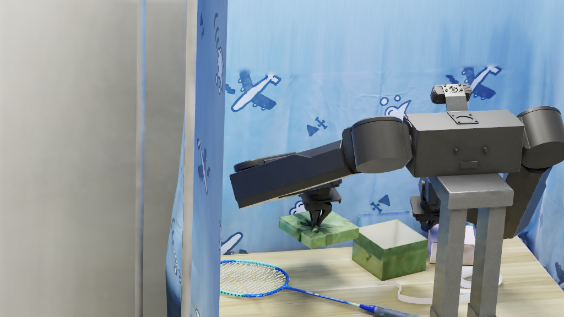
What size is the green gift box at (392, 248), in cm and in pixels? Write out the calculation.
Physical size ≈ 21.9 cm
Edge pixels: (351, 258), (427, 241)
Size in the image = √((427 - 351)² + (258 - 241)²) = 78 px
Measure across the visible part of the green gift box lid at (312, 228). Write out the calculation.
Physical size ≈ 16.7 cm
Edge pixels: (288, 233), (350, 222)
Size in the image = √((350 - 288)² + (233 - 222)²) = 63 px
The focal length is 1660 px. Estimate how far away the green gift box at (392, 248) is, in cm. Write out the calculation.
Depth = focal length · physical size / size in the image = 1660 · 21.9 / 78 = 466.1 cm
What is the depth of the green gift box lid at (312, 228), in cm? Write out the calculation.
Depth = focal length · physical size / size in the image = 1660 · 16.7 / 63 = 440.0 cm
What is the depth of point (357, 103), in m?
4.505
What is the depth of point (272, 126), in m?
4.472
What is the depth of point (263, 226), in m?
4.578
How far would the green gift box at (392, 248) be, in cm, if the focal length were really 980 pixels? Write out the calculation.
Depth = focal length · physical size / size in the image = 980 · 21.9 / 78 = 275.2 cm
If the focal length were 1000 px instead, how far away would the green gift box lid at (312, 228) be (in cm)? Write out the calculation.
Depth = focal length · physical size / size in the image = 1000 · 16.7 / 63 = 265.1 cm
